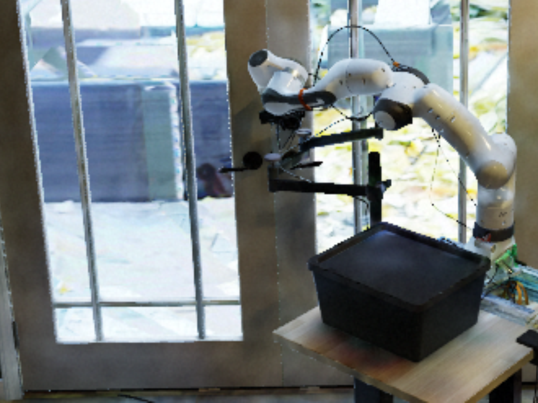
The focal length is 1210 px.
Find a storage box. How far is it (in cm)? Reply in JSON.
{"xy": [348, 314], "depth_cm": 329.6}
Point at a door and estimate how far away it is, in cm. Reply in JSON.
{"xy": [88, 7], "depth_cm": 383.4}
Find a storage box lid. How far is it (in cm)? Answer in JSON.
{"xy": [423, 283], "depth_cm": 324.2}
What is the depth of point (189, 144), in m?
3.99
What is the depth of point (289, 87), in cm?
364.4
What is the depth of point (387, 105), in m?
3.45
